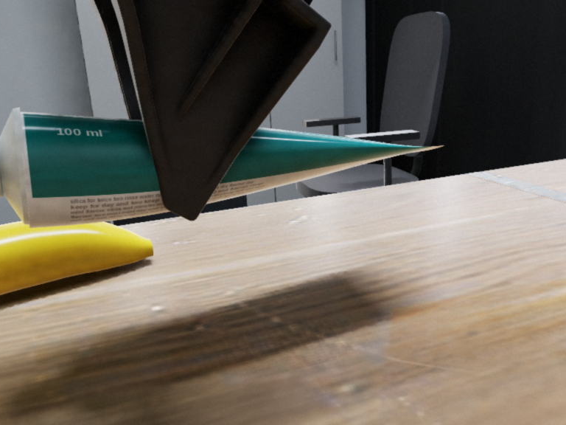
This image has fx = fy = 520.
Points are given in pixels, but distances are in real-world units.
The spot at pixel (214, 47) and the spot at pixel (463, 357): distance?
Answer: 13.8 centimetres.
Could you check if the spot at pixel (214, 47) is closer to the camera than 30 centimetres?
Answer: Yep.
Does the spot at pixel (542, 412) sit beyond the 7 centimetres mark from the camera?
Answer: Yep.
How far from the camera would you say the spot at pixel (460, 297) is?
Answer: 23.4 centimetres.
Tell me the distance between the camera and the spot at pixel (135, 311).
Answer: 24.1 centimetres.
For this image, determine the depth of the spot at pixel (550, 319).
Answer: 21.1 centimetres.
